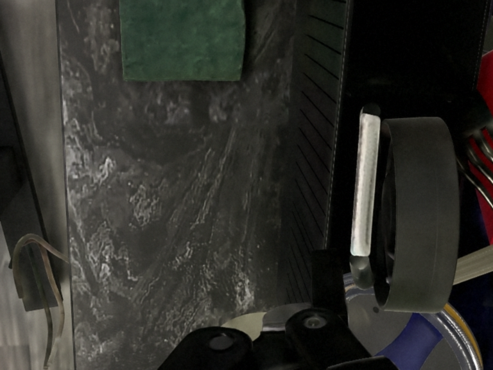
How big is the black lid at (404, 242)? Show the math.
True size: about 7.4 cm
Edges: (400, 311), (413, 117)
Size in the image = sqrt((413 - 400)^2 + (311 - 117)^2) = 194 px
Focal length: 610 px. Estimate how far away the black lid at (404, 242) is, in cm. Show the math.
Distance = focal length * true size / size in the image = 610 * 7.4 / 194 = 23.3 cm
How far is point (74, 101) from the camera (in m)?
0.375
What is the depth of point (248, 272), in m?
0.439
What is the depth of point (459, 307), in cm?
31.2
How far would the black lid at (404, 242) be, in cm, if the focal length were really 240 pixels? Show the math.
Distance = focal length * true size / size in the image = 240 * 7.4 / 194 = 9.2 cm
